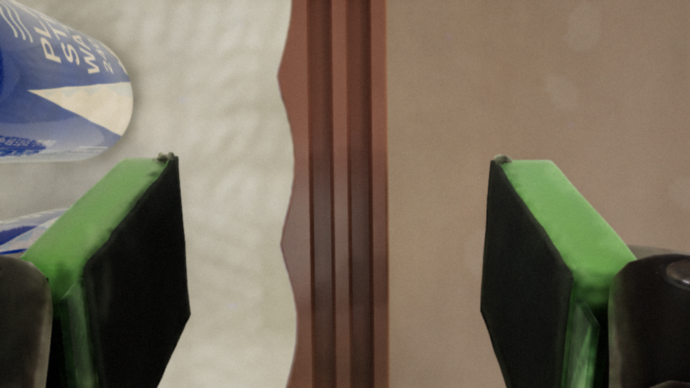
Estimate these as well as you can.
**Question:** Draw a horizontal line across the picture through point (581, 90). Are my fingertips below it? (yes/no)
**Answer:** Yes.

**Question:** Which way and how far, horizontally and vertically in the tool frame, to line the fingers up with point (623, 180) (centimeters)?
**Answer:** It's 12.2cm right and 6.0cm down in the gripper's frame.

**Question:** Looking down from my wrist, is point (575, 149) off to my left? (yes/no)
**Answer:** No.

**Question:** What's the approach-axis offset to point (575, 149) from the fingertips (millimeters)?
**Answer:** About 216mm along the axis.

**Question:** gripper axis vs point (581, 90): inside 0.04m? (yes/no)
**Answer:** No.

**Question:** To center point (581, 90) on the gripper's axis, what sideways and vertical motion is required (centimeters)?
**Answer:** In gripper coordinates, pointing the fingers straight at point (581, 90) calls for a shift of 10.3cm right and 2.2cm down.

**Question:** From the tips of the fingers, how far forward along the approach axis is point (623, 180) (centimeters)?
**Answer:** It's 21.3cm.

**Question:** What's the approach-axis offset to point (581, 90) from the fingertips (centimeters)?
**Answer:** That'd be 22.3cm.

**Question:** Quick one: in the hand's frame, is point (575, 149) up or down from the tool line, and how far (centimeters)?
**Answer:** For the arm to point straight at point (575, 149), its up/down shift in the gripper frame is 4.7cm down.

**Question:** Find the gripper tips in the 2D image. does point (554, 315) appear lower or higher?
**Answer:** Point (554, 315) is lower in the 2D image.

